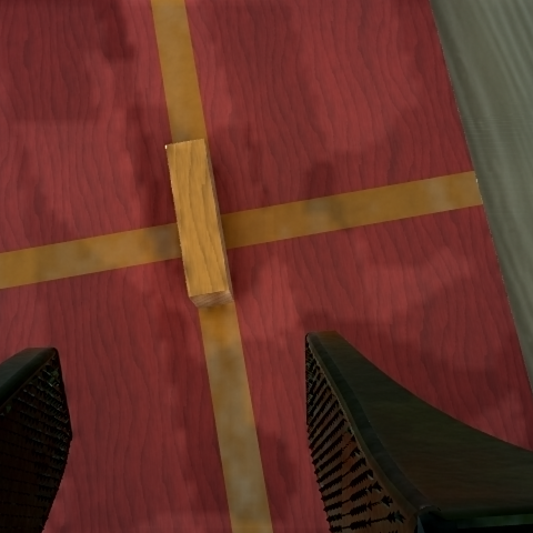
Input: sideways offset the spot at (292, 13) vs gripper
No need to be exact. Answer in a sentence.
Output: The left/right displacement of the spot at (292, 13) relative to the tool tip is 0.04 m right.
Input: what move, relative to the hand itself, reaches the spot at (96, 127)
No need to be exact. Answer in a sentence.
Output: For the tool tip to get to the spot at (96, 127), move it 0.05 m left, 0.03 m up and 0.16 m forward.
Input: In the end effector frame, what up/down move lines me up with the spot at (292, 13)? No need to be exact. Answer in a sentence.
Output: According to the wrist camera, the spot at (292, 13) sits relative to the claw's center line at 0.07 m up.
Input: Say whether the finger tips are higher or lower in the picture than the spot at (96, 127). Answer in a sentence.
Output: The finger tips are lower in the picture.
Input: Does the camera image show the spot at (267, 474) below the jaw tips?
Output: Yes.
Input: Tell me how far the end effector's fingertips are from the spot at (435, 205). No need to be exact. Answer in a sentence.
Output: Measured from the fingertips, the spot at (435, 205) is 0.15 m away.
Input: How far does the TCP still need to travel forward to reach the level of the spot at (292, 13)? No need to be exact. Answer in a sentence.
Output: Looking down the gripper's axis, the fingertips are behind the spot at (292, 13) by 0.18 m.
